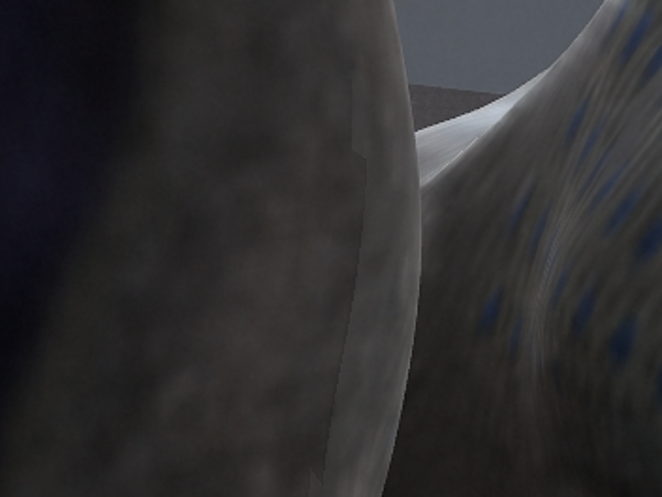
Prompt: Depth check: which is nearer the camera, point (211,268) or point (563,484)? Answer in a sentence.
Response: Checking point (211,268) against point (563,484), the one with less depth is point (211,268).

Prompt: Depth of point (525,313) from the viewer? Answer in a sentence.
Response: The distance between the camera and point (525,313) comes out to 425 millimeters.

Prompt: what's the real distance point (525,313) to point (10,238)
Tell me briefly.
Response: Straight-line distance, point (525,313) to point (10,238): 138 millimeters.

Prompt: Point (17,258) and point (211,268): distance? Answer in a sentence.
Response: Measured point to point, point (17,258) and point (211,268) are 14 millimeters apart.

